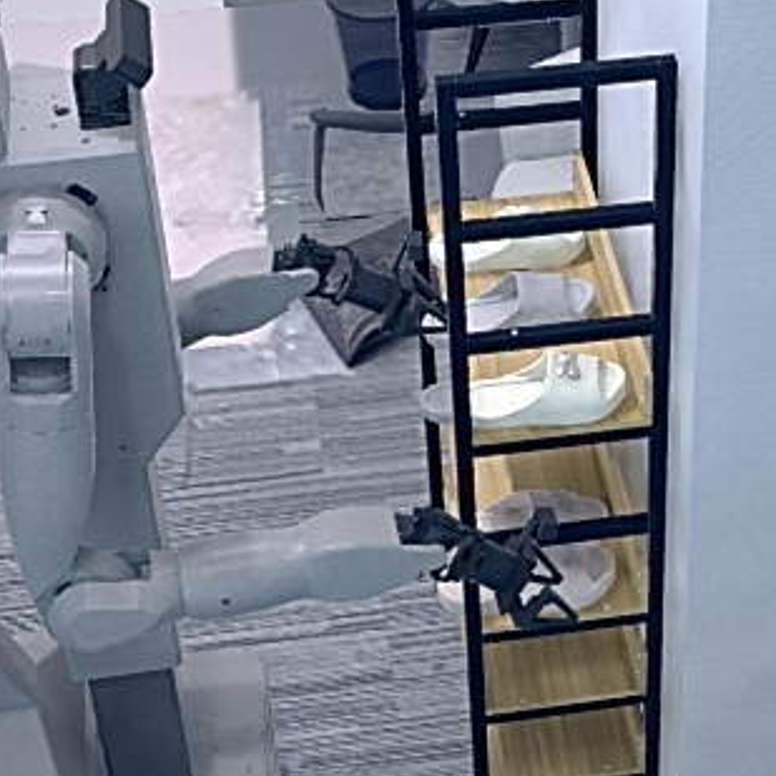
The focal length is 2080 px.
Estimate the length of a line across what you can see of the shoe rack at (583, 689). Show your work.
True size: about 30.4 cm
Edges: (449, 354), (670, 339)
Size in the image = sqrt((670 - 449)^2 + (354 - 339)^2) = 222 px
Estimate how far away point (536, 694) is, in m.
3.27
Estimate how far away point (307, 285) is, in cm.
289.5
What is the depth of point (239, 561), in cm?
259.4
